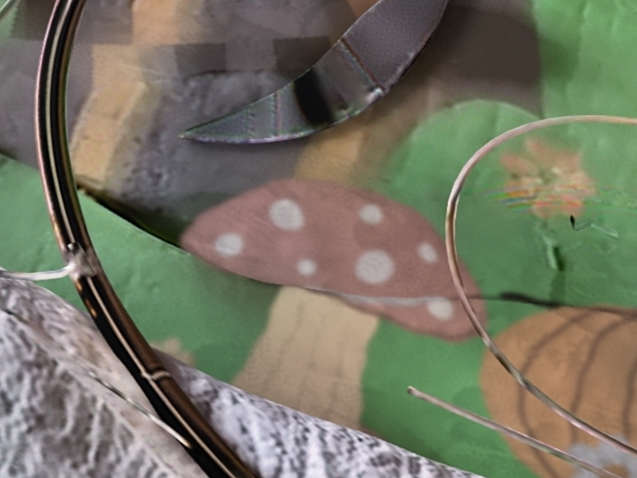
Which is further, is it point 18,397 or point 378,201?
point 378,201

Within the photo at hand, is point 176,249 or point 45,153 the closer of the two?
point 45,153

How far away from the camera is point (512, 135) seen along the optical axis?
0.703 meters

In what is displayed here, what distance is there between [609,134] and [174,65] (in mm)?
174

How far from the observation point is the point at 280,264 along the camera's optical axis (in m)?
0.712

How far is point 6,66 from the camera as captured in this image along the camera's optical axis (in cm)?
74.2

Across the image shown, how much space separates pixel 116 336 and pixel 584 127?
0.245 m

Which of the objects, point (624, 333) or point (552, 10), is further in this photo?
point (552, 10)

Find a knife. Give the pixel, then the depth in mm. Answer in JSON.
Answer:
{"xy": [374, 62], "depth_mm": 763}

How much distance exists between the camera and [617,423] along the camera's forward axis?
0.697 metres

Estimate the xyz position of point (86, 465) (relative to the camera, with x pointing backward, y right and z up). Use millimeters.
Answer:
(-573, -68, -66)

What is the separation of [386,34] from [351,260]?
4.12 inches

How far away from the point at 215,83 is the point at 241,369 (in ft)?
0.416

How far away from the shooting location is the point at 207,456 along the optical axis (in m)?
0.584

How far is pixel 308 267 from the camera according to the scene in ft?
2.341

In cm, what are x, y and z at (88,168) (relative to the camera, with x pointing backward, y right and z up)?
(-72.3, -8.5, 2.6)

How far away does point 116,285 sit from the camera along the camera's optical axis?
2.279 feet

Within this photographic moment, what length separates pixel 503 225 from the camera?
2.419ft
